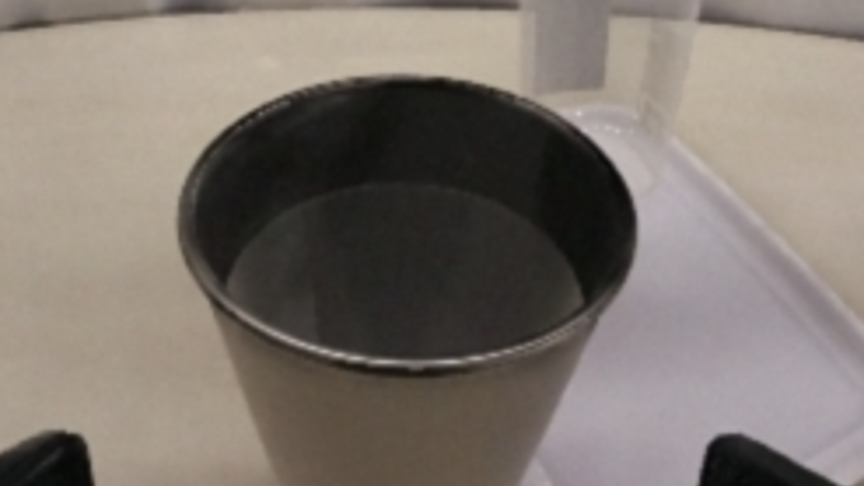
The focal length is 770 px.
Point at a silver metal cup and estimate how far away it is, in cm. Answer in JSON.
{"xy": [379, 389], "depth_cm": 12.4}
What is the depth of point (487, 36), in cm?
50.8
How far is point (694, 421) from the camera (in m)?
0.282
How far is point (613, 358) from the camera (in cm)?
30.4
